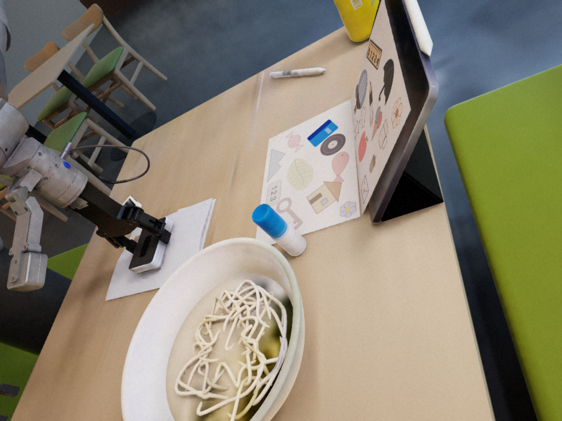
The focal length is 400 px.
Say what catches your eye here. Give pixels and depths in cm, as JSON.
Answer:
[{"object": "flat sticker sheet", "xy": [299, 174], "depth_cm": 57.6}, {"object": "white bowl", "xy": [248, 297], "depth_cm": 40.5}, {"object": "stylus", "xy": [419, 32], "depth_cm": 34.9}, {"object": "small dark grey box", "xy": [151, 257], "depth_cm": 62.3}, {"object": "thin white pen", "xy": [320, 70], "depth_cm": 69.3}]

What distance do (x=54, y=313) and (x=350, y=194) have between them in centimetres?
68.7

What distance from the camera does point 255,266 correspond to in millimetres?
417

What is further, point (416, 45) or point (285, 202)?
point (285, 202)

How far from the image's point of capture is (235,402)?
34.3 centimetres

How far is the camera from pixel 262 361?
1.150 feet

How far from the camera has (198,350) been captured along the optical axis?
0.41 m

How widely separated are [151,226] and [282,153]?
0.749 feet

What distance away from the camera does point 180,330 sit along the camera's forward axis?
0.44 meters

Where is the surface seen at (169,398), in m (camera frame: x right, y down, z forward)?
(-0.108, 0.183, 0.393)

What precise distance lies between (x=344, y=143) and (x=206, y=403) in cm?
36.6

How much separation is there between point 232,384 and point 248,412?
3.2 centimetres

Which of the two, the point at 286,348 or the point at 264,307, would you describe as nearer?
the point at 286,348

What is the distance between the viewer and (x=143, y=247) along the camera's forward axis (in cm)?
65.4

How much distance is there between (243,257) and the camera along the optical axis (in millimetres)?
421

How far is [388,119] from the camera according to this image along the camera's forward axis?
16.13 inches

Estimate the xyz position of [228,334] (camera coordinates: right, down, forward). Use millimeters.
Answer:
(-52, 122, 397)

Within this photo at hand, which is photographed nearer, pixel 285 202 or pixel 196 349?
pixel 196 349
